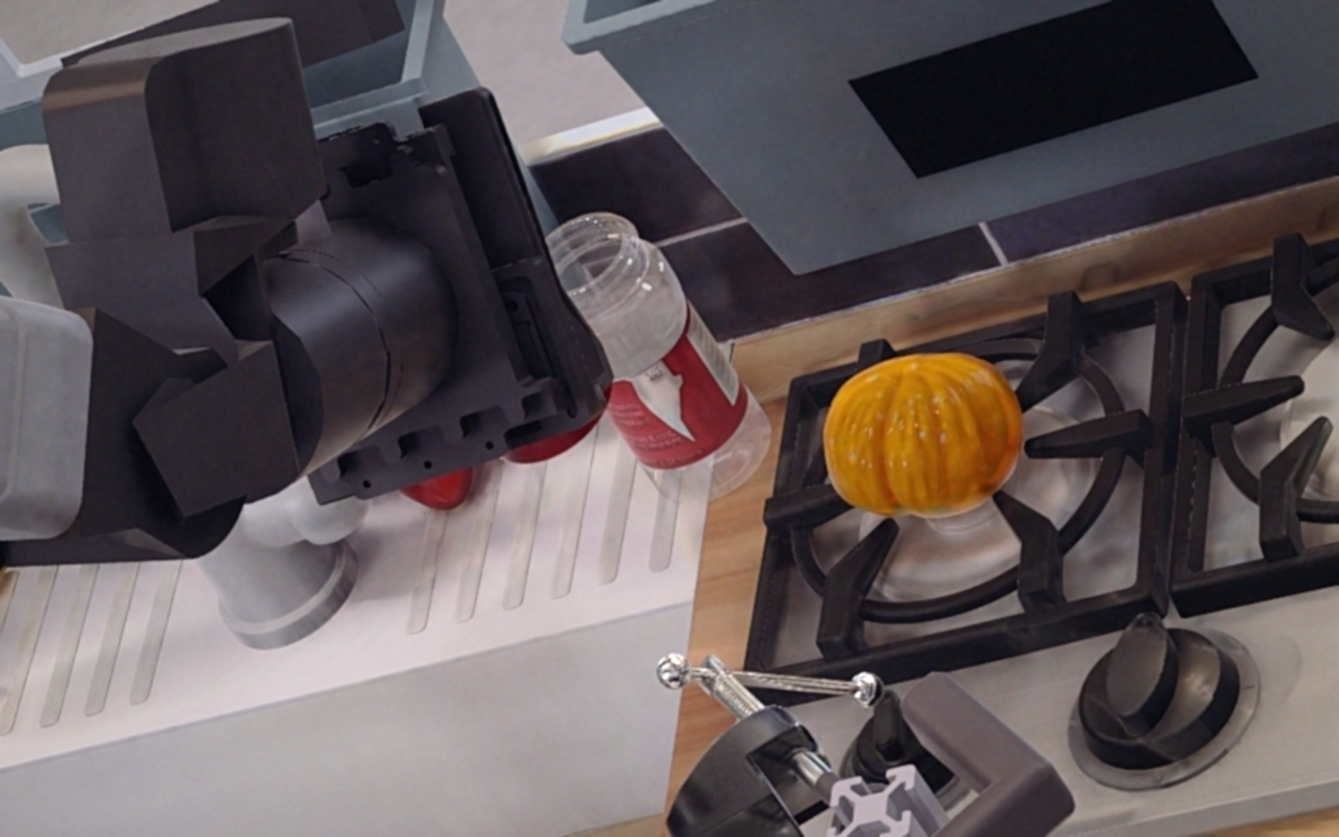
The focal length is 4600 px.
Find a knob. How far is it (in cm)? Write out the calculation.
Pixel: (1189, 688)
Edges: (1101, 762), (1208, 639)
Size in pixels = √((1208 − 1101)² + (762 − 639)²) = 163 px
Actual size ≈ 4.7 cm
Distance = focal length × actual size / size in pixels = 4600 × 4.7 / 163 = 132.6 cm
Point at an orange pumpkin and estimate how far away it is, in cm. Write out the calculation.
Pixel: (946, 429)
Edges: (823, 435), (1023, 435)
Size in pixels = 1023 − 823 = 200 px
Actual size ≈ 6.0 cm
Distance = focal length × actual size / size in pixels = 4600 × 6.0 / 200 = 138.0 cm
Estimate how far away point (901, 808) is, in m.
1.006
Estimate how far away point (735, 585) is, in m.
1.464
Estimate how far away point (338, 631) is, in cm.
154.1
